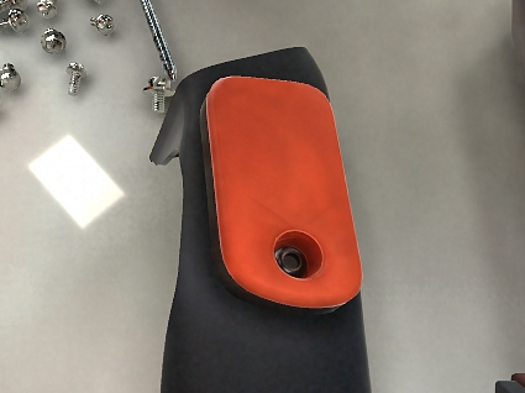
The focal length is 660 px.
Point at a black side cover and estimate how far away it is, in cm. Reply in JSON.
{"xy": [277, 375], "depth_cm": 17.1}
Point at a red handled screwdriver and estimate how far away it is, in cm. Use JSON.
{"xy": [157, 29], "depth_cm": 31.4}
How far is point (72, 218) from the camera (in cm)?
28.5
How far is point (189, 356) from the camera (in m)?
0.172
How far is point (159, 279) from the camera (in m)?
0.261
